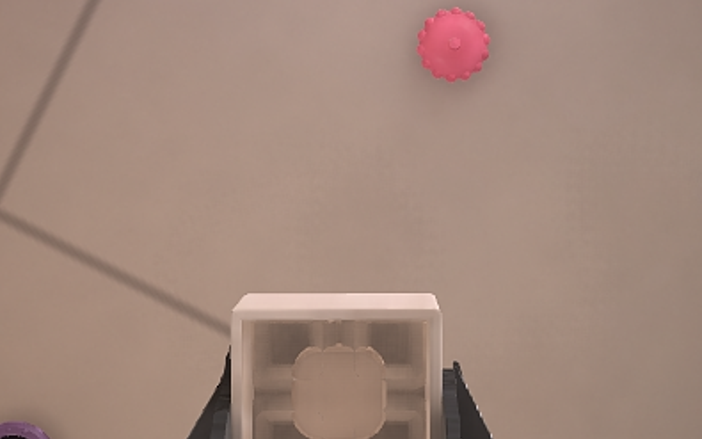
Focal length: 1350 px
> What's the spatial distance between the white square block seen at [303, 388] and the pink round toy seen at [461, 41]?
[A] 0.719 m
[B] 0.354 m
[C] 0.505 m
[D] 0.249 m
[B] 0.354 m
> Estimate depth: the white square block seen at [303, 388].
[A] 0.093 m
[B] 0.144 m
[C] 0.340 m
[D] 0.221 m
[B] 0.144 m
> How far is point [262, 372] from point [313, 407]?
0.007 m.
> Estimate depth: the pink round toy seen at [461, 41].
[A] 0.835 m
[B] 0.485 m
[C] 2.474 m
[D] 1.437 m
[B] 0.485 m
> I'm wondering how far point [292, 356] is from point [432, 18].
[A] 0.780 m
[B] 0.357 m
[B] 0.357 m
> Check whether the distance from the camera to point [432, 18] is below 0.7 m.
[A] Yes
[B] No
[A] Yes
